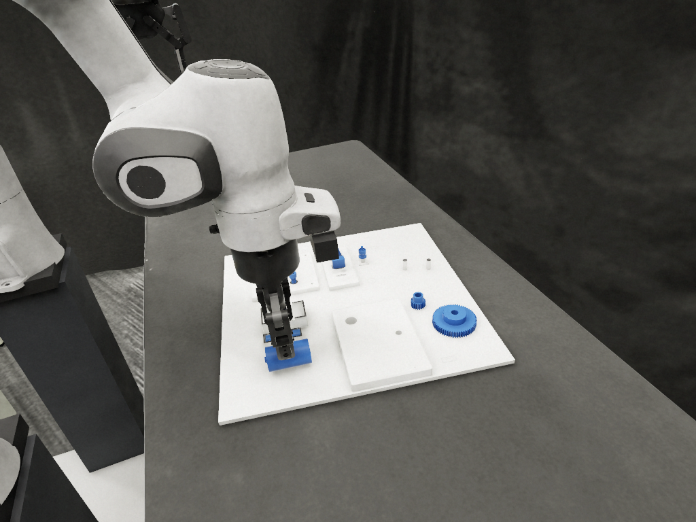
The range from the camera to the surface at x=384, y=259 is 836 mm.
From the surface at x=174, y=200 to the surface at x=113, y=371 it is 754 mm.
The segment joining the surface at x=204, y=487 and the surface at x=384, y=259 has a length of 465 mm.
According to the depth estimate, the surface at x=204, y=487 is 510 mm from the camera.
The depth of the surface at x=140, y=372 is 1701 mm.
